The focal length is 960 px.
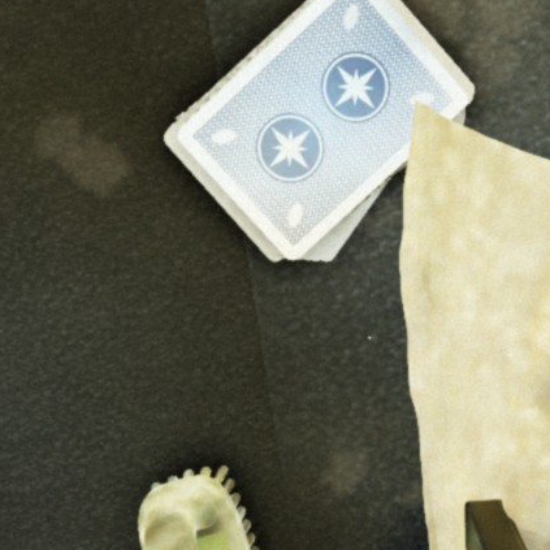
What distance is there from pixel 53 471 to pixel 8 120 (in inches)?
5.43

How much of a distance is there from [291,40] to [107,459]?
0.178m

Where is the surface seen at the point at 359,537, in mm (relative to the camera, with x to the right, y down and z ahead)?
(34, 107, 386)

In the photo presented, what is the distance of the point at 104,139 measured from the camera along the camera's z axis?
0.375 metres

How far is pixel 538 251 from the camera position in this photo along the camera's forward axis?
0.166 metres

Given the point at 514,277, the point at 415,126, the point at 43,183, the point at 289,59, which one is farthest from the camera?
the point at 43,183

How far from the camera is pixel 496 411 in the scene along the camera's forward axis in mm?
183

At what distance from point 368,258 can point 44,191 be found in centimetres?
12.6

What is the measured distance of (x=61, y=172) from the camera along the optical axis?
1.238ft

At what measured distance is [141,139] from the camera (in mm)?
374

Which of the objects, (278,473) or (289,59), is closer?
(289,59)

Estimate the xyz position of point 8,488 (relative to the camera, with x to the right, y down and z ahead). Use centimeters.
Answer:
(-10.7, 8.6, 39.3)

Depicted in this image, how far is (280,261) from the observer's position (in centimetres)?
37.5

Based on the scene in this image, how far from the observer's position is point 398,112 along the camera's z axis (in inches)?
13.77

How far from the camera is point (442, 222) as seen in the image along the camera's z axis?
0.239 metres

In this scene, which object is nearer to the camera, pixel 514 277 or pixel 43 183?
pixel 514 277

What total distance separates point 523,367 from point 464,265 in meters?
0.058
